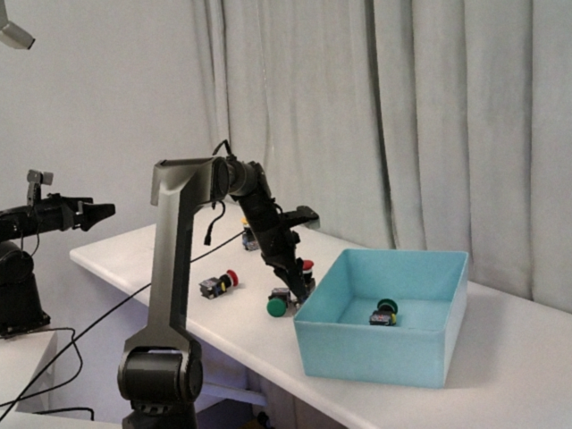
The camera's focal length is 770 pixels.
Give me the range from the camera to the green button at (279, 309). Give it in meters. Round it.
1.4 meters.
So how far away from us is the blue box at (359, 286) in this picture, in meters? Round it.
1.5 meters.
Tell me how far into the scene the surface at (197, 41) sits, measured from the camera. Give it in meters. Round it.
2.0 meters.
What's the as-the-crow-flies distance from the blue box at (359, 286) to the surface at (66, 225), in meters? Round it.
0.6 meters.
